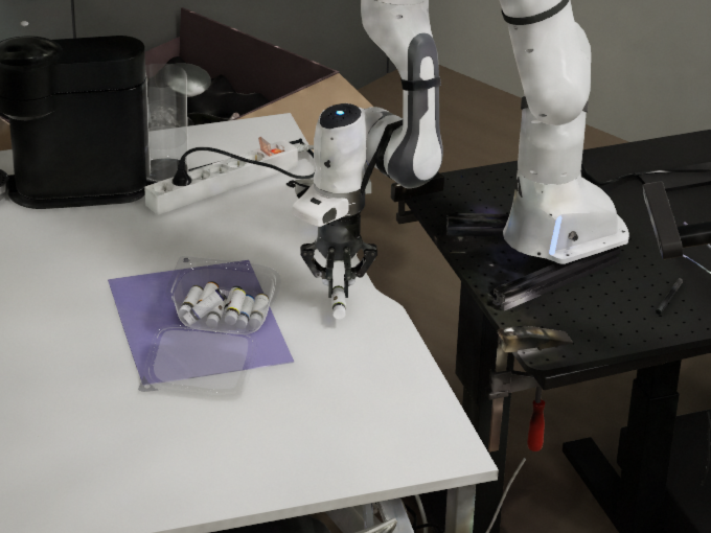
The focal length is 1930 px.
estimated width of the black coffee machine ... 0.8 ft.
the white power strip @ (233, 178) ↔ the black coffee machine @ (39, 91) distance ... 1.4 ft.
